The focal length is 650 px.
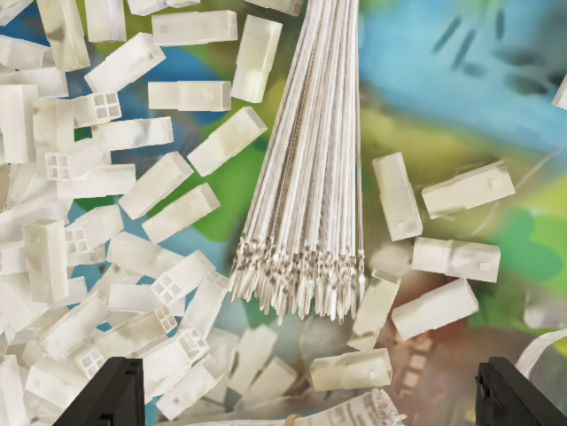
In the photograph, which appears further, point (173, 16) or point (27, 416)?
point (27, 416)

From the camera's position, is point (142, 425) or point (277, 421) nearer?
point (142, 425)

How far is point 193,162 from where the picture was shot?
0.218 m

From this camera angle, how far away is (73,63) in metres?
0.222

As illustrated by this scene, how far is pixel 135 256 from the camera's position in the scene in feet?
0.755

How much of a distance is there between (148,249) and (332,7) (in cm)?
10.4

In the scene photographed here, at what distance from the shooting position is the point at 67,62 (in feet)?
0.729

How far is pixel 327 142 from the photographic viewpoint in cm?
20.1

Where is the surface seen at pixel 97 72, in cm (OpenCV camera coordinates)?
(-6.3, -4.8, 22.0)

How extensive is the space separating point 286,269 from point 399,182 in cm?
4.5

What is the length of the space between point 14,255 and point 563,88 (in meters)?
0.178

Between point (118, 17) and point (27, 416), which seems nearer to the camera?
point (118, 17)

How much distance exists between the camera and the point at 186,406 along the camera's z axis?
238 mm

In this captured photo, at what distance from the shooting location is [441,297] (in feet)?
0.673

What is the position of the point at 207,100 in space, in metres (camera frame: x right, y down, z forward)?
(-0.025, -0.037, 0.212)

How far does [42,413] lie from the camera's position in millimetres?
241
